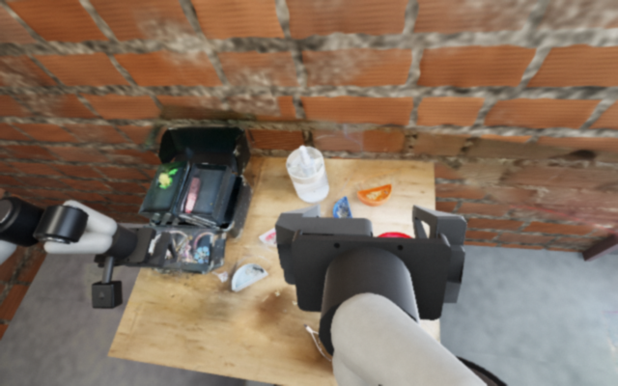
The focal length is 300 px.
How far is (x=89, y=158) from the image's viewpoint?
1.209 m

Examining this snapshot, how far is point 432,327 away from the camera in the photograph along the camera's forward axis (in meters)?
0.704

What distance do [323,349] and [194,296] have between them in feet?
1.233

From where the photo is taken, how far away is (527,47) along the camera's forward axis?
583 mm

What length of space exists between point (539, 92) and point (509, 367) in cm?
115.2

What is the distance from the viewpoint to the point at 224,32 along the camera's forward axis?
2.087 ft

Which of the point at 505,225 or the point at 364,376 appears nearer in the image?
the point at 364,376

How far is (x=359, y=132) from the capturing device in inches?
33.98

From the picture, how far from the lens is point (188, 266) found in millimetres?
759

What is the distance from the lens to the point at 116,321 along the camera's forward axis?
1605mm

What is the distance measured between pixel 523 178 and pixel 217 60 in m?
0.965

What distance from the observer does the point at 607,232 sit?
120.2cm

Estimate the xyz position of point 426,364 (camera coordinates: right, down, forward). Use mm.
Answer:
(42, 62, 108)

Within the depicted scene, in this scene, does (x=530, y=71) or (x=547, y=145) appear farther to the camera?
(x=547, y=145)

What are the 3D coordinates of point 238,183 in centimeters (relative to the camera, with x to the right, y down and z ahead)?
(-21.6, -2.8, 93.1)

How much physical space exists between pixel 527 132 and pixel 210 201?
0.855 meters

